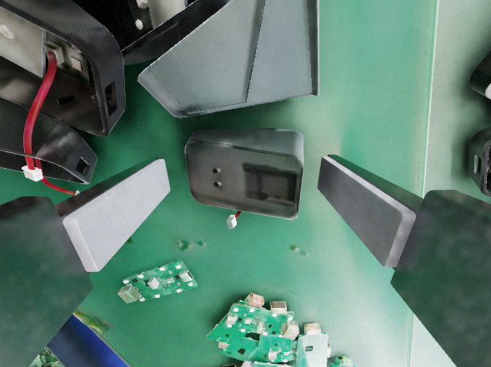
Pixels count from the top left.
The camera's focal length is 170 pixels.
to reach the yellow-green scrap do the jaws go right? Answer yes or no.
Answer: No.
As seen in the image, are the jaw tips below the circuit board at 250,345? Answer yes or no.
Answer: No.
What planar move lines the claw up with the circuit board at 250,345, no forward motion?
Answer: Right: 0.5 centimeters / down: 18.5 centimeters.
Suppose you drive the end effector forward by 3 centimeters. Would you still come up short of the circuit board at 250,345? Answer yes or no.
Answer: No.
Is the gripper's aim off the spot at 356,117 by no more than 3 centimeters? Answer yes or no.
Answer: No.
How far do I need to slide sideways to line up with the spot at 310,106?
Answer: Right: 3.7 centimeters.
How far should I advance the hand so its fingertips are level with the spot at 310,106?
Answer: 2.0 centimeters.
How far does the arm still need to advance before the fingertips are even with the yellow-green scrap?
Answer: 1.8 centimeters.
